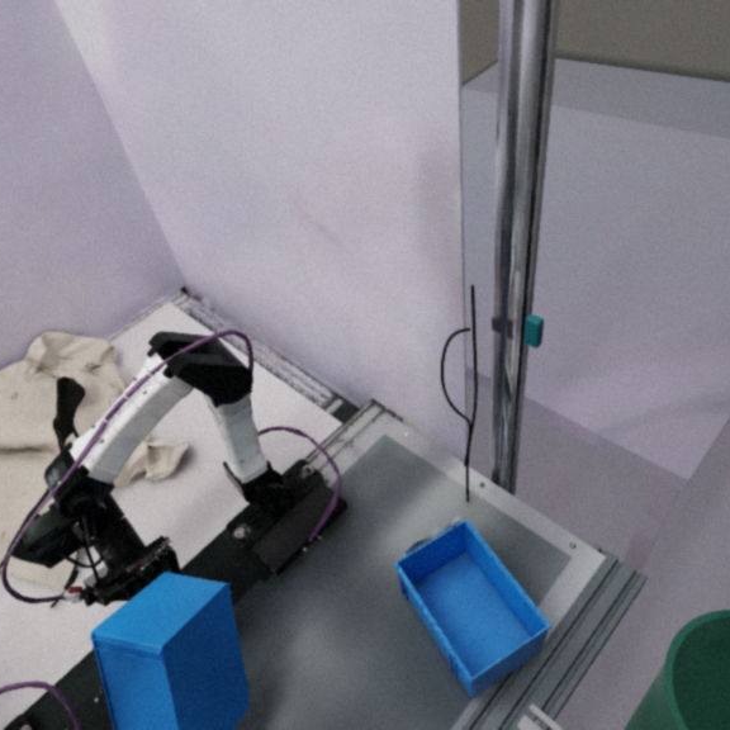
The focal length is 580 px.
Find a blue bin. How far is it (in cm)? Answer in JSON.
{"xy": [175, 638], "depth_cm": 67.6}
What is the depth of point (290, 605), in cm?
99.8
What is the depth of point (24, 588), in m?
1.108
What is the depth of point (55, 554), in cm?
80.5
